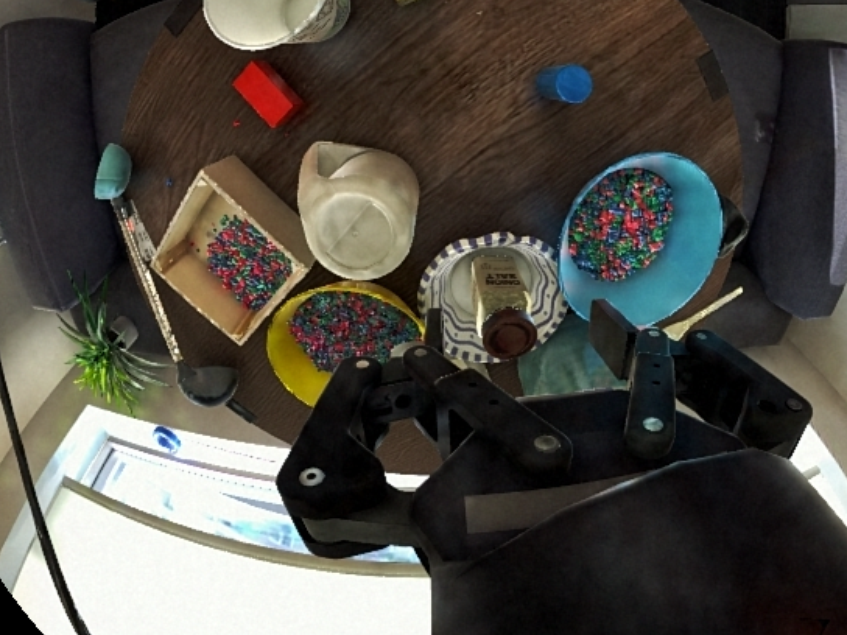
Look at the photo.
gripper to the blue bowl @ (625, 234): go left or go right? right
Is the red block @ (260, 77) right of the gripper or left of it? left
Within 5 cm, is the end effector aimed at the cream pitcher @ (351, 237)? no
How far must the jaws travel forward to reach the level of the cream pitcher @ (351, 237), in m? 0.092 m
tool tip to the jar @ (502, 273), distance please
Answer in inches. 6.6 in
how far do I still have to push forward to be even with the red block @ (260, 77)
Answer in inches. 5.5 in
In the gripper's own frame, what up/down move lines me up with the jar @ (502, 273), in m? down: 0.031 m
